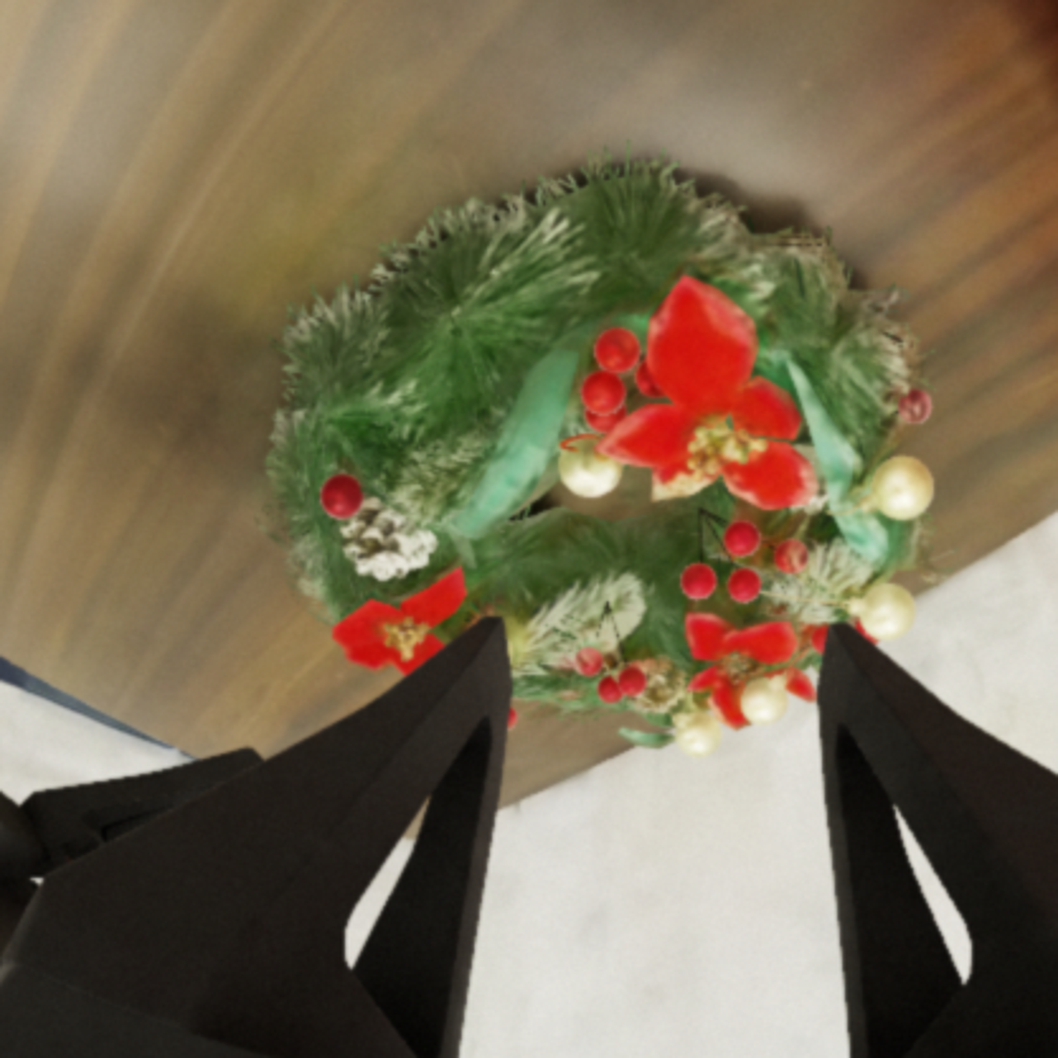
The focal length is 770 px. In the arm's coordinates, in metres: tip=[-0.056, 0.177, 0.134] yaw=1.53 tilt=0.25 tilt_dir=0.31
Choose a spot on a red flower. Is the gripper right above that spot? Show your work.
Red flower: at (673, 440)
Where the gripper would land: (622, 164)
Offset right in the image: about 0.013 m
Offset up in the image: about -0.068 m
Image right, in the arm's axes = (cos(yaw), sin(yaw)) = (cos(1.53), sin(1.53)) = (0.041, 0.999)
Image up, in the arm's axes = (-sin(yaw), cos(yaw)) = (-0.999, 0.041)
Move = offset right * image right + offset up * image up = 0.013 * (0.041, 0.999) + (-0.068) * (-0.999, 0.041) = (0.068, 0.010) m
New position = tip + move = (-0.056, 0.177) + (0.068, 0.010) = (0.012, 0.187) m
Length of the move = sqrt(0.068^2 + 0.010^2) = 0.069 m
Lined up (within 0.02 m)? 0.069 >= 0.02, so no
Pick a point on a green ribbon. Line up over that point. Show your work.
Green ribbon: at (835, 463)
Where the gripper would land: (622, 164)
Offset right in the image: about 0.075 m
Offset up in the image: about -0.091 m
Image right, in the arm's axes = (cos(yaw), sin(yaw)) = (cos(1.53), sin(1.53)) = (0.041, 0.999)
Image up, in the arm's axes = (-sin(yaw), cos(yaw)) = (-0.999, 0.041)
Move = offset right * image right + offset up * image up = 0.075 * (0.041, 0.999) + (-0.091) * (-0.999, 0.041) = (0.094, 0.071) m
New position = tip + move = (-0.056, 0.177) + (0.094, 0.071) = (0.038, 0.248) m
Length of the move = sqrt(0.094^2 + 0.071^2) = 0.118 m
Lined up to begin with (within 0.02 m)? 0.118 >= 0.02, so no
